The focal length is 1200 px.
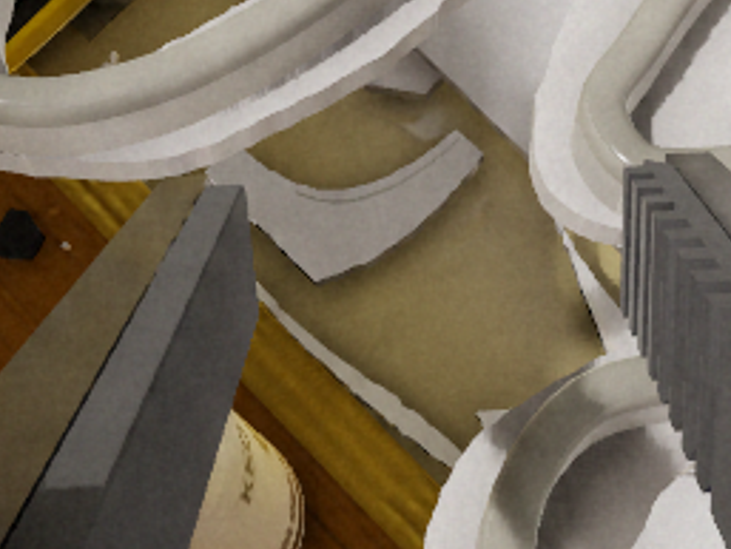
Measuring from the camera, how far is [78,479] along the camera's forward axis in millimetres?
52

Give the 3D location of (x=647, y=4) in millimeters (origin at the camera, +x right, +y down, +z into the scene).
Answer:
(36, -35, 155)

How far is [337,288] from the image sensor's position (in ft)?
1.18

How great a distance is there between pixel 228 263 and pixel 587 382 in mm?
58

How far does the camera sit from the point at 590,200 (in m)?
0.15

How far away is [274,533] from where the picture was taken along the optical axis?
0.30 m

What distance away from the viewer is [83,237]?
37.6 centimetres

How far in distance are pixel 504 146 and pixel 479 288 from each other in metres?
0.05

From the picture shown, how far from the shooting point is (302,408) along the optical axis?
1.131 feet

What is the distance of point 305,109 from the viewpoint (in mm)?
162

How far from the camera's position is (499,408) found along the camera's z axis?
0.34m

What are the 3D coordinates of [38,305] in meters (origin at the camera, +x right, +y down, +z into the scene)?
(-0.098, 0.010, 0.369)
